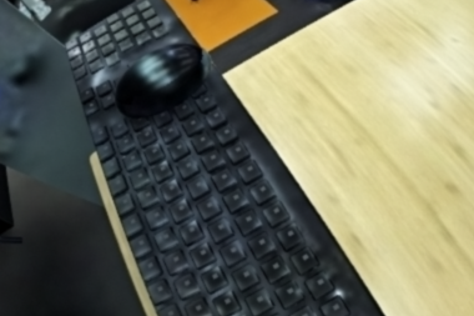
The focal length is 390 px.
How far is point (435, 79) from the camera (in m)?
0.340
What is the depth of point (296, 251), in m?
0.240
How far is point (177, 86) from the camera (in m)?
0.315
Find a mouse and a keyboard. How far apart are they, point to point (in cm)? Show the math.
Mouse: at (139, 84), depth ≈ 31.5 cm
Keyboard: at (208, 186), depth ≈ 28.0 cm
Difference across the image ≈ 9.8 cm
Depth difference = 31.5 − 28.0 = 3.5 cm
Total distance = √(difference across the image² + depth difference²) = √(9.8² + 3.5²) = 10.4 cm
